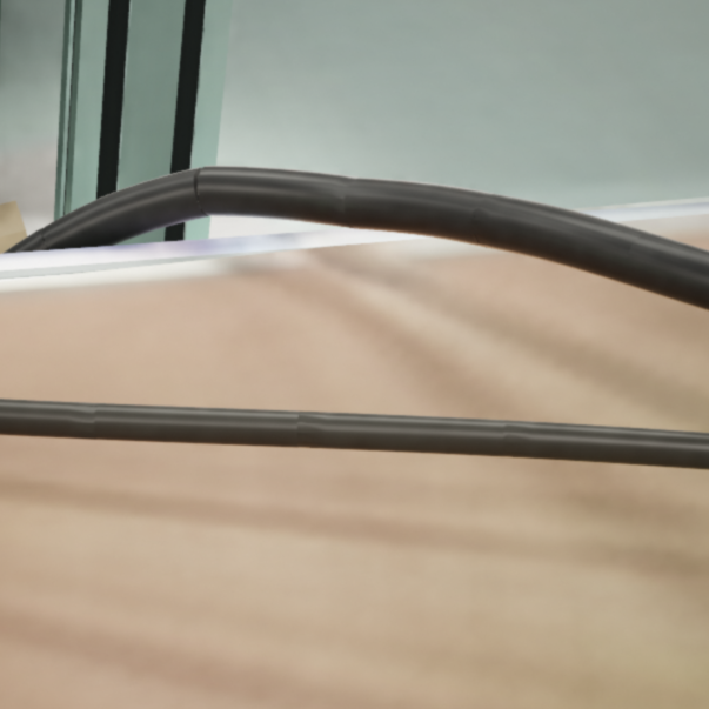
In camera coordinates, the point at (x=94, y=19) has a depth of 45.0 in.
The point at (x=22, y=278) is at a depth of 18.8 in.
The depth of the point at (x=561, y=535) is 16.8 in.
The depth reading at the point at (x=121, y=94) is 46.4 in.
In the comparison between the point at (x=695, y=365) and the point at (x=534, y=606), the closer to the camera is the point at (x=534, y=606).
